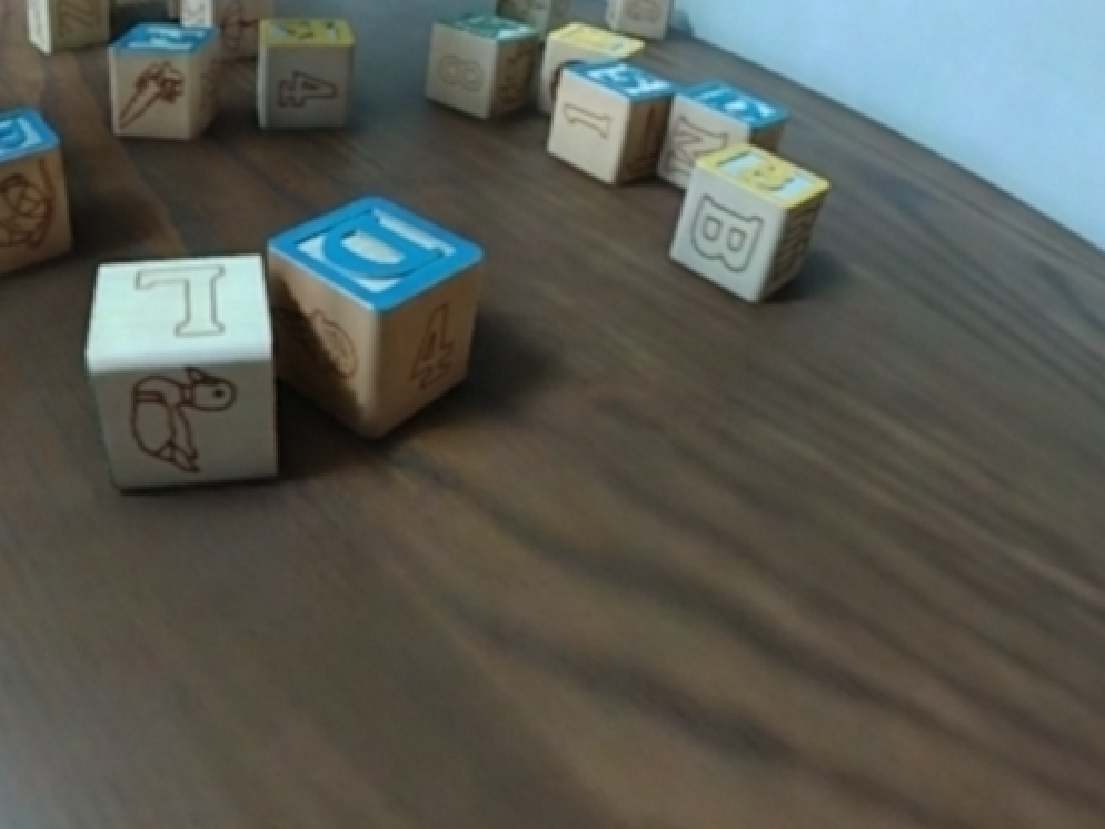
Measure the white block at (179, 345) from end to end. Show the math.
Real size ≈ 4.0 cm
Edges: (173, 262), (189, 484)
Size in pixels = √((189 − 173)² + (484 − 262)²) = 223 px
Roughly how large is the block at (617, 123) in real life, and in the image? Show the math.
Real size ≈ 3.7 cm
Edges: (556, 106), (664, 136)
Size in pixels = √((664 − 556)² + (136 − 106)²) = 112 px
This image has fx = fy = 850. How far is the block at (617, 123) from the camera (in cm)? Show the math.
Distance = focal length × real size / size in pixels = 850 × 3.7 / 112 = 28.1 cm
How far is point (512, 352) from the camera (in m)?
0.192
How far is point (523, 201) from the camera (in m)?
0.252
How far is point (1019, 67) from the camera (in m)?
0.318
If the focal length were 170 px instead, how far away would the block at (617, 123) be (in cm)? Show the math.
Distance = focal length × real size / size in pixels = 170 × 3.7 / 112 = 5.6 cm
